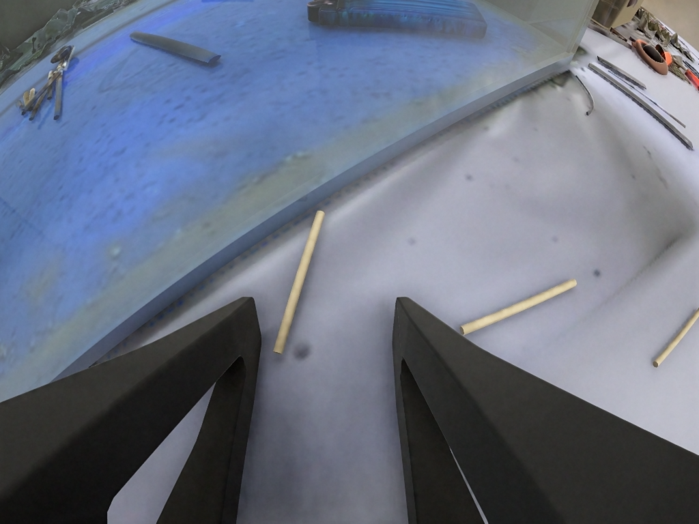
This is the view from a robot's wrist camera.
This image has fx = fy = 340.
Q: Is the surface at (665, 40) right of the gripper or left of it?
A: Right for the surface at (665, 40).
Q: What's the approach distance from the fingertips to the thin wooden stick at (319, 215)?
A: 26 millimetres forward.
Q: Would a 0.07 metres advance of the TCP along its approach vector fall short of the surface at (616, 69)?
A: yes
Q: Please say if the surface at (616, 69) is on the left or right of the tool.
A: Right, as far as I can tell.
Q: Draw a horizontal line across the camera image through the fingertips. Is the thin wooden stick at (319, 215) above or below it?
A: The thin wooden stick at (319, 215) appears above the fingertips in the camera image.
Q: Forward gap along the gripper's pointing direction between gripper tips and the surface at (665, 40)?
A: Estimated 219 millimetres.
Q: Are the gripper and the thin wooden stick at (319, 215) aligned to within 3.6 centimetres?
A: yes
